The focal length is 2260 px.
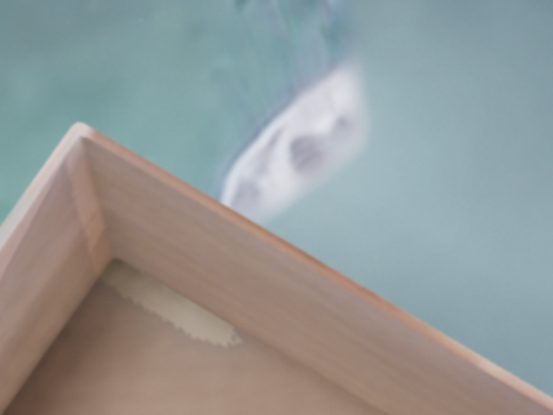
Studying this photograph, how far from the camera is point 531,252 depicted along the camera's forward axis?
1.475 meters

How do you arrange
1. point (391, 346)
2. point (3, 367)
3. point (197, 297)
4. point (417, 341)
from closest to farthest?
point (417, 341), point (391, 346), point (3, 367), point (197, 297)

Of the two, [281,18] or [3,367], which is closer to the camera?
[3,367]

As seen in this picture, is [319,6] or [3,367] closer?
[3,367]

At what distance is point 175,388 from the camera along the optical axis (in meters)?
1.450

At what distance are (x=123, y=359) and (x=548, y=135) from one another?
12.37 inches

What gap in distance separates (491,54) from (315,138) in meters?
0.130

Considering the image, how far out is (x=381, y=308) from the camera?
103.4cm

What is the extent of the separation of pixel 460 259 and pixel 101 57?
27.0cm

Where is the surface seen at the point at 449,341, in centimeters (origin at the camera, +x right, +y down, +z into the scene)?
(7.9, 6.1, 103.2)

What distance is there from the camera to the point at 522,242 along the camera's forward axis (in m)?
1.476

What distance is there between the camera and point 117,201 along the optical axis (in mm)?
1195

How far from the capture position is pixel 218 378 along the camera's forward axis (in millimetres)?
1452

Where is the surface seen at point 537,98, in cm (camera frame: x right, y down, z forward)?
(17.2, -7.2, 149.1)

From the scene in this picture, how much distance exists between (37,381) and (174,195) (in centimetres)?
41.6

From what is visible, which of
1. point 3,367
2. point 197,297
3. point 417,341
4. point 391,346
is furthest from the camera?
point 197,297

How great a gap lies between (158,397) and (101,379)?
0.039 metres

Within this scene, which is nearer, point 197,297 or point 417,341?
point 417,341

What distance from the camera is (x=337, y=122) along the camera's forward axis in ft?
4.871

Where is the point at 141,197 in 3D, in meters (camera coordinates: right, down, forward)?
(-0.068, -0.005, 1.130)

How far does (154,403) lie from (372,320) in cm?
39.2

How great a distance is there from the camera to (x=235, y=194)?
1.476m

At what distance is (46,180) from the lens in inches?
40.93
